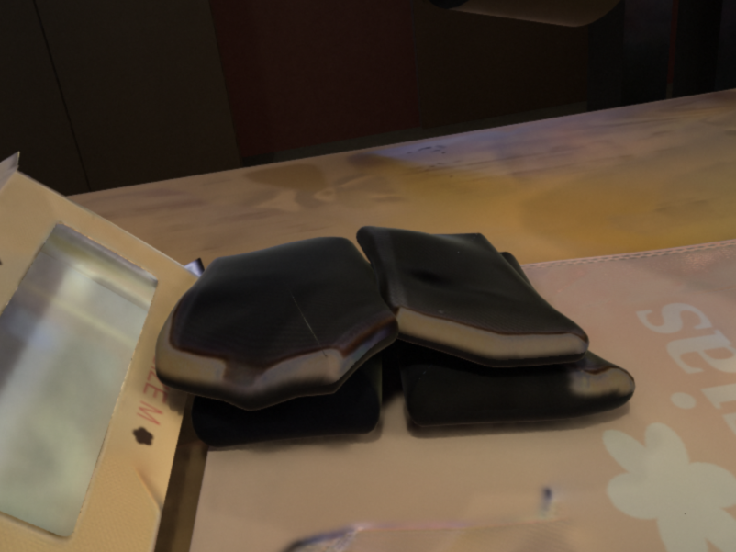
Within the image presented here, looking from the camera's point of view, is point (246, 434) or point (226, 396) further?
point (246, 434)

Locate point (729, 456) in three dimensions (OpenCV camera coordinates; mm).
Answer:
(120, 60, 271)

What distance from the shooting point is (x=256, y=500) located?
263 millimetres

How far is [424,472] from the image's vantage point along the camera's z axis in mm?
275

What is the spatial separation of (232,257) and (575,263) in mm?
166

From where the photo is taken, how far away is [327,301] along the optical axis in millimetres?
271

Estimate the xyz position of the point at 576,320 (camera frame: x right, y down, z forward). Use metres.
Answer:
(0.090, 0.019, 0.350)

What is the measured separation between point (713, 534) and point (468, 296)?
0.106m

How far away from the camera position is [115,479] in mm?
242

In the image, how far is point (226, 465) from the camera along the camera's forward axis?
0.280 metres

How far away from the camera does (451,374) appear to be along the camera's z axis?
27.5cm

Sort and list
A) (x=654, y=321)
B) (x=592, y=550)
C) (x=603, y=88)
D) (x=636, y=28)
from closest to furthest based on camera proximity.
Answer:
(x=592, y=550), (x=654, y=321), (x=636, y=28), (x=603, y=88)

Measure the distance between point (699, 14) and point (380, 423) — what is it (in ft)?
2.145

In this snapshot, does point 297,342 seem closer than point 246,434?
Yes

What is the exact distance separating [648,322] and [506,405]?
103mm

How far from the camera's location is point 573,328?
0.891 feet

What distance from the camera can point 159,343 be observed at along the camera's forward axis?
0.267 m
